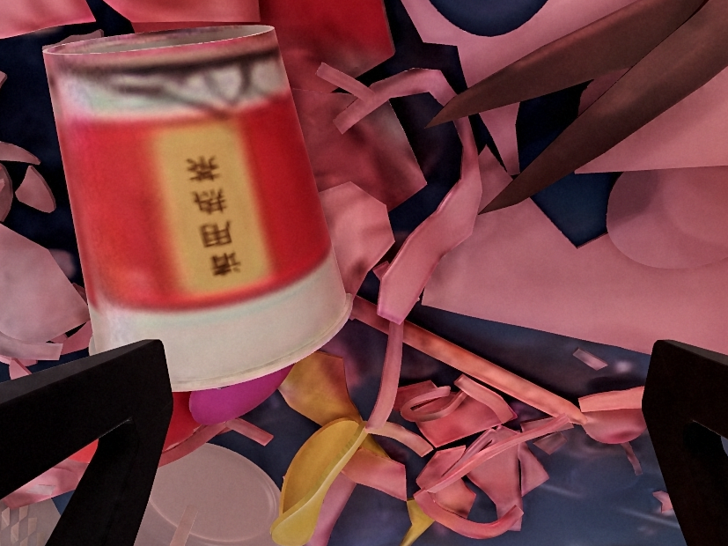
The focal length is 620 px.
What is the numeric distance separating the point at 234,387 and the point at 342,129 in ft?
0.32

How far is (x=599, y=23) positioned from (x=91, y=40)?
0.14m

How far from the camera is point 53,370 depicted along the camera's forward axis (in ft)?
0.26

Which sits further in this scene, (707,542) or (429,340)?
(429,340)

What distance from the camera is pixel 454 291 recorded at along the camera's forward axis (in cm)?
22.6

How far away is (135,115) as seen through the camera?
13.9 centimetres

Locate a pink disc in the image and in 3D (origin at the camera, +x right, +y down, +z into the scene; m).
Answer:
[641, 208], at (0.089, -0.021, 0.197)

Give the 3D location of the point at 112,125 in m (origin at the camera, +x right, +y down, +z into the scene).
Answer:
(-0.056, -0.033, 0.140)

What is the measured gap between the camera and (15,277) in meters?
0.20

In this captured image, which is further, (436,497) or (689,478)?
(436,497)

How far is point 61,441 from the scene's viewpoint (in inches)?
2.94

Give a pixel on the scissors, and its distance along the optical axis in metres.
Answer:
(702,39), 0.161 metres

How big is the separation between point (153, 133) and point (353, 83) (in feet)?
0.20

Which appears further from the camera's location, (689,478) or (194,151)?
(194,151)

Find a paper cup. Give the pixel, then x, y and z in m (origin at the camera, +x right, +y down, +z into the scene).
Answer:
[132, 119], at (-0.051, -0.034, 0.139)

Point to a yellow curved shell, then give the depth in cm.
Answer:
[335,446], 26.3 cm

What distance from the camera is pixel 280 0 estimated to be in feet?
0.58

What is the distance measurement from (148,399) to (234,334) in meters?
0.06

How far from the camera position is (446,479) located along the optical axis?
0.826ft

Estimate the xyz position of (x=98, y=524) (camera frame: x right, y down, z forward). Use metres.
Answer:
(-0.036, 0.034, 0.087)

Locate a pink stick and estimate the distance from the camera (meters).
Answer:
[465,359], 0.234 meters

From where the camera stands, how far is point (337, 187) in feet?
0.62
